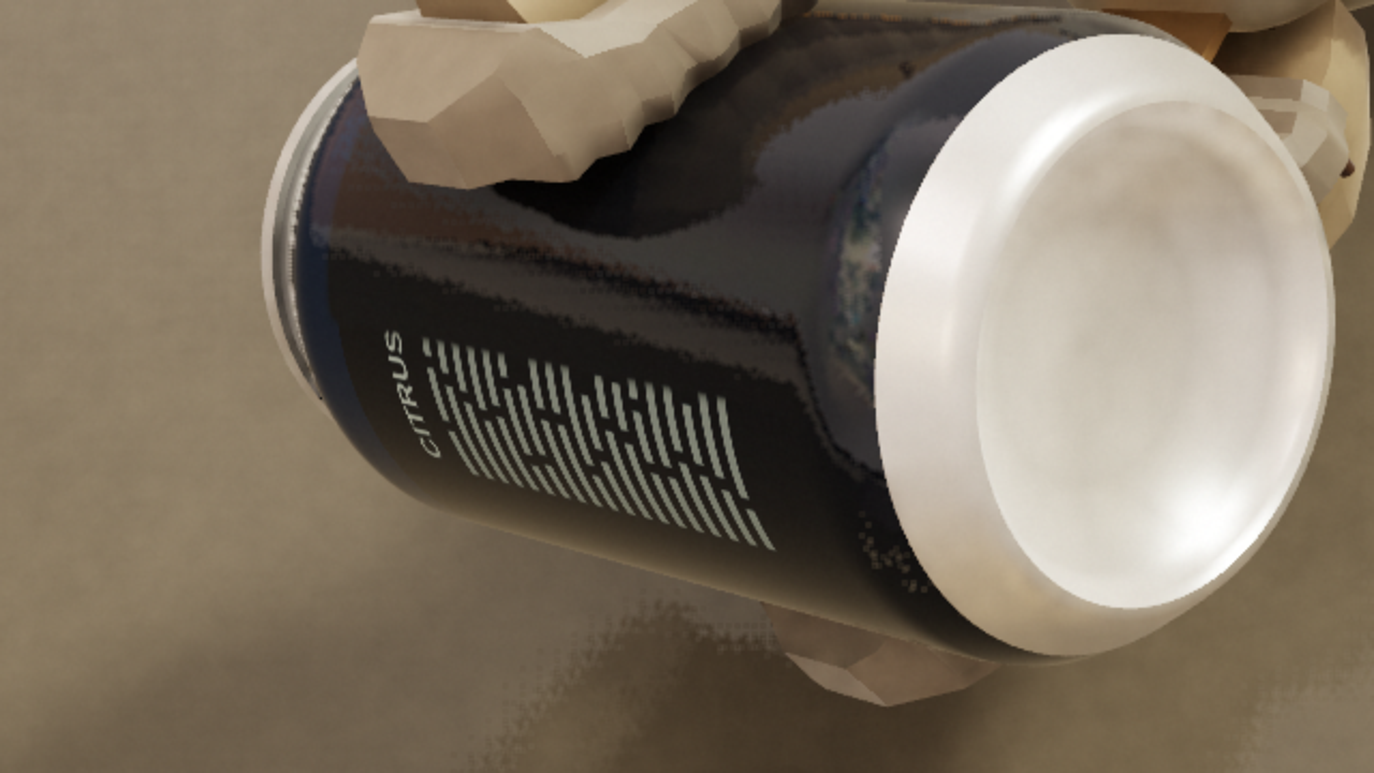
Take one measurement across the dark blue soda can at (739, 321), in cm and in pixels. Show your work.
Actual size ~ 12.3 cm
Endpoints: (266, 298), (1333, 351)
Size in the image = sqrt((1333 - 266)**2 + (351 - 298)**2) = 1068 px
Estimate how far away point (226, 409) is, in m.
0.482
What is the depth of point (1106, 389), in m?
0.324
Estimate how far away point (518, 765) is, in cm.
44.9
